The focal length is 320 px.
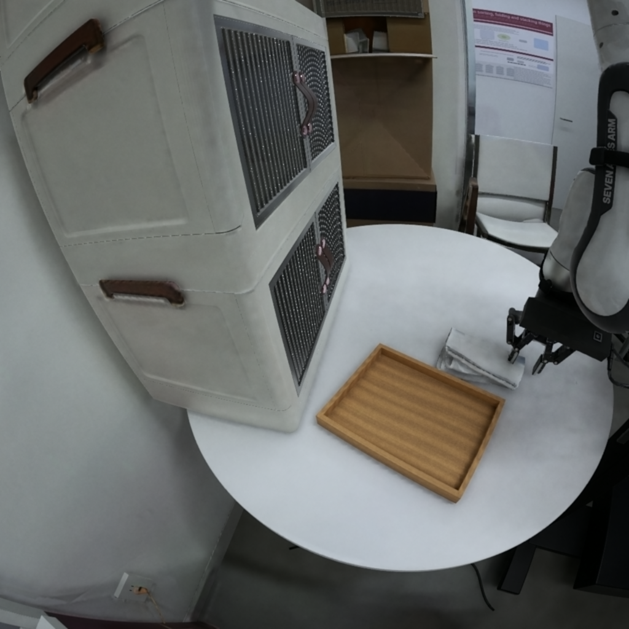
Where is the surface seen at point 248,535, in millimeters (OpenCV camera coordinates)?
(-237, 792, 946)

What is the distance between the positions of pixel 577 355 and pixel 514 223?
1087 mm

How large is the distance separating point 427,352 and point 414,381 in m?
0.079

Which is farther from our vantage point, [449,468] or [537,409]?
[537,409]

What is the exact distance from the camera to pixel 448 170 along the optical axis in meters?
1.488

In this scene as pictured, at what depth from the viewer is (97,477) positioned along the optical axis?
442 millimetres

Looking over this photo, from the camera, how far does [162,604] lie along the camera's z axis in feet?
1.809

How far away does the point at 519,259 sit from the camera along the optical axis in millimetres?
756

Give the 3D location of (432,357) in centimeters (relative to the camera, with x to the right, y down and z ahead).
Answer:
(21.2, 7.7, 54.9)

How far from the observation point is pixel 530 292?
0.647 metres

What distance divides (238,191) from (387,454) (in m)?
0.366

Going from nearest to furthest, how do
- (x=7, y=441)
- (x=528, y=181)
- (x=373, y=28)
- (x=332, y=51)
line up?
(x=7, y=441) < (x=332, y=51) < (x=373, y=28) < (x=528, y=181)

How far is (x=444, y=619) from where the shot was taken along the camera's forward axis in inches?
24.69

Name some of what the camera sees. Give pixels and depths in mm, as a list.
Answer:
- white folded towel [466,363]: 481 mm
- wooden tray wall [496,416]: 412 mm
- chair [517,166]: 1207 mm

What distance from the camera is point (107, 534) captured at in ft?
1.444

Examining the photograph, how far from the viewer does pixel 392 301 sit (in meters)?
0.679

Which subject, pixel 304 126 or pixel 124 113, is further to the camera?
pixel 304 126

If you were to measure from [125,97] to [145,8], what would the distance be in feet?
0.256
